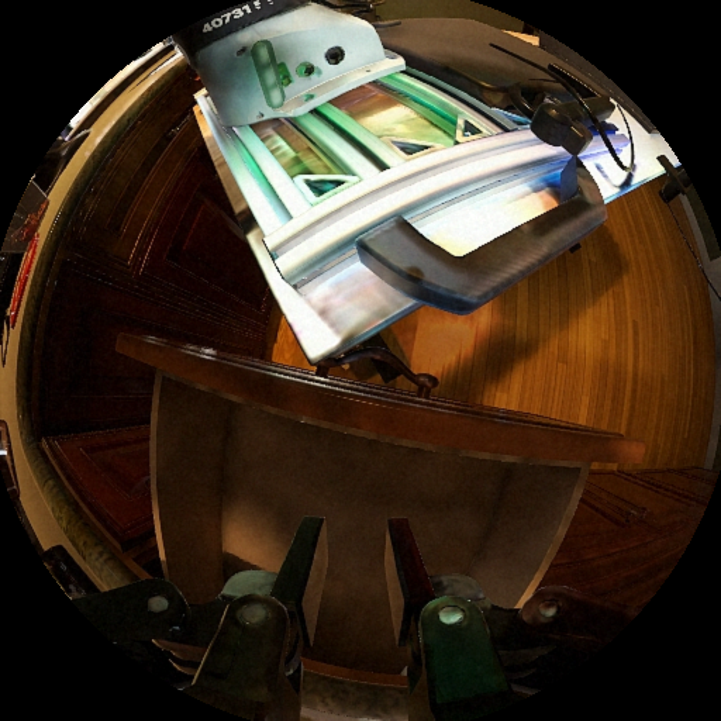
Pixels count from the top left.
Out of the point at (93, 331) and the point at (545, 563), closest to the camera is the point at (545, 563).
The distance between the lens and the point at (417, 376) is 18 cm.
The distance between the lens and the point at (297, 104) is 15 cm.
Straight-line distance, the point at (296, 427) to the point at (368, 614): 26 cm.
In this image, the depth of the point at (371, 590) is roughly 22 cm.
distance from the point at (417, 376) to the point at (297, 104) is roughly 27 cm
The distance between the lens and the point at (368, 614) is 21 cm.
